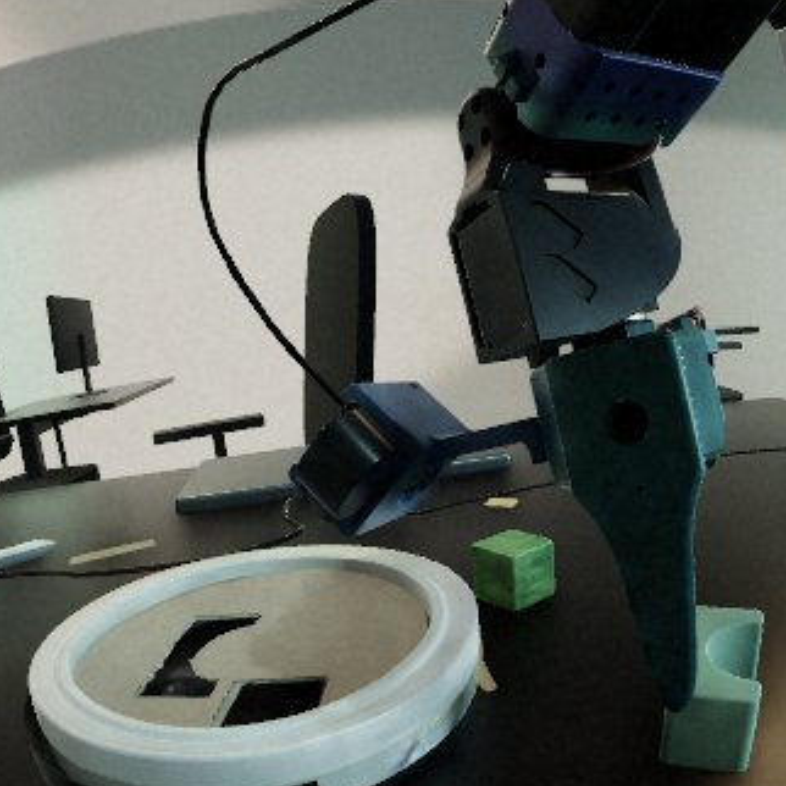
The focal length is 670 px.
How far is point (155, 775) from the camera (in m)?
0.176
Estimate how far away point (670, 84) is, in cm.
12.6
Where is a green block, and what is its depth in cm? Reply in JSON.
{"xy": [528, 579], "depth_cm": 30.4}
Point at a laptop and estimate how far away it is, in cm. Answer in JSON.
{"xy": [235, 474], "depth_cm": 61.7}
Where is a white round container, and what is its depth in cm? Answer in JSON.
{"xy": [325, 657], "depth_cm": 24.5}
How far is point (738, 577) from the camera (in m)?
0.296
